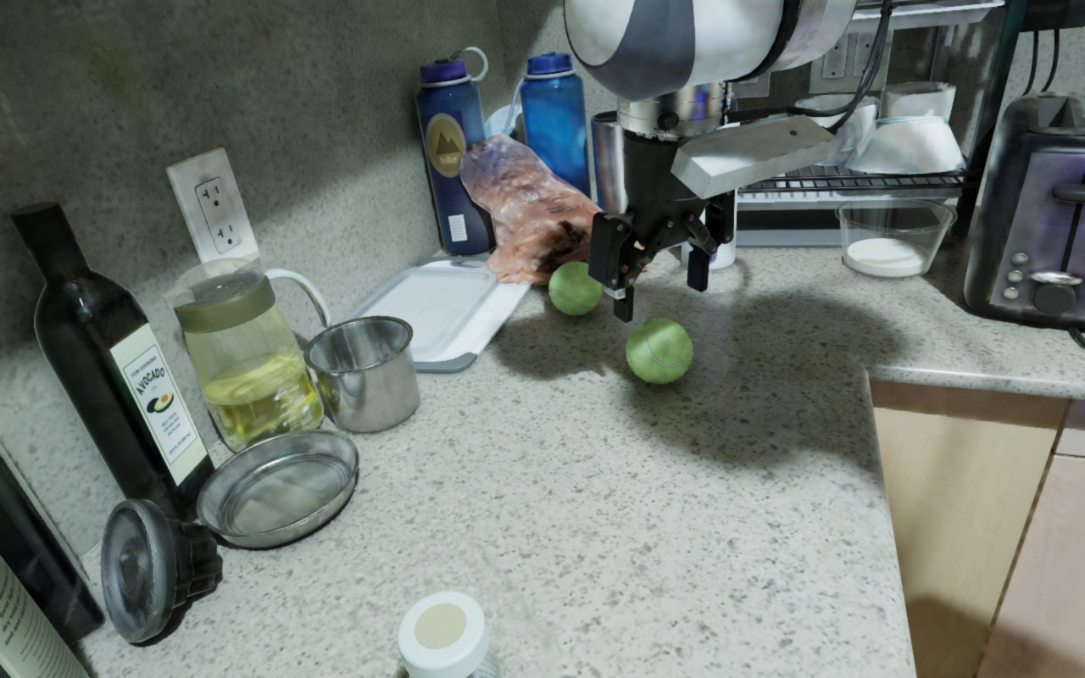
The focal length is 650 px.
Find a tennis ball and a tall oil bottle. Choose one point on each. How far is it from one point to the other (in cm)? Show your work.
Tennis ball: pixel (669, 341), depth ~ 62.0 cm
Tall oil bottle: pixel (86, 311), depth ~ 45.7 cm
Gap in the image plane ~ 44.4 cm
Depth gap = 62.0 - 45.7 = 16.3 cm
Total distance = sqrt(gap in the image plane**2 + depth gap**2) = sqrt(44.4**2 + 16.3**2) = 47.3 cm
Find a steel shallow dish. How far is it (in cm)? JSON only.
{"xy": [271, 509], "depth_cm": 54.7}
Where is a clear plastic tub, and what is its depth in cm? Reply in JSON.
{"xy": [887, 244], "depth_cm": 77.1}
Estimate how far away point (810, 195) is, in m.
0.95
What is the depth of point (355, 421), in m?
0.62
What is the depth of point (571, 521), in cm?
50.7
